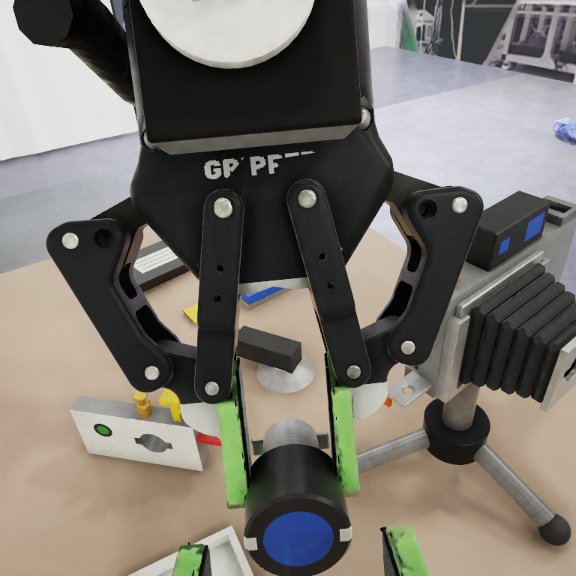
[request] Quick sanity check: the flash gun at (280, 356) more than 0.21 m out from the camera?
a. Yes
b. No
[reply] a.
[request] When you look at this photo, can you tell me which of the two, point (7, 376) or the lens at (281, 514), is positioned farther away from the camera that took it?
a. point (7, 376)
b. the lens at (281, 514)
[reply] a.
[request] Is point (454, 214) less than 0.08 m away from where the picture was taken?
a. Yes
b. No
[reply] b.
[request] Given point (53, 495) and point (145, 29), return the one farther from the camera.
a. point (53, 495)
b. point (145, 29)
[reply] a.
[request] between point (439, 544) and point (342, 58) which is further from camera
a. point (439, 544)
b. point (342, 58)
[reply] a.
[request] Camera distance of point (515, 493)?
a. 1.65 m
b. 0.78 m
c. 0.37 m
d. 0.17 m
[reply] c.
